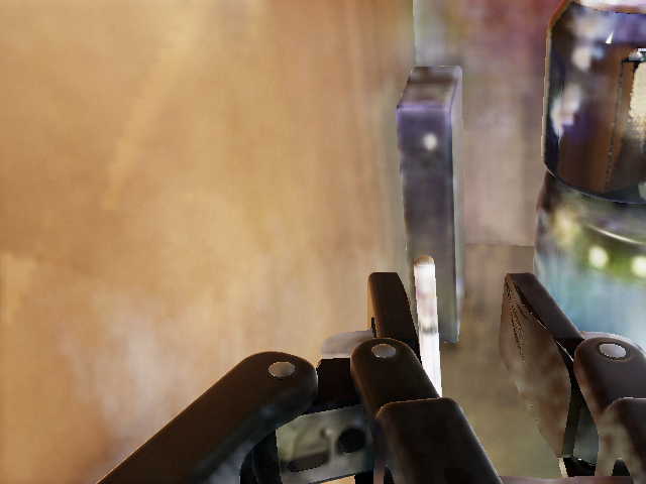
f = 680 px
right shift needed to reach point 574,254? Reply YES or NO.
YES
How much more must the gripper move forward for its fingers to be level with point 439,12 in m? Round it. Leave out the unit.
0.19
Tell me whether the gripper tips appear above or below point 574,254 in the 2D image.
below
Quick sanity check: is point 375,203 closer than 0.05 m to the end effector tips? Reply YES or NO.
NO
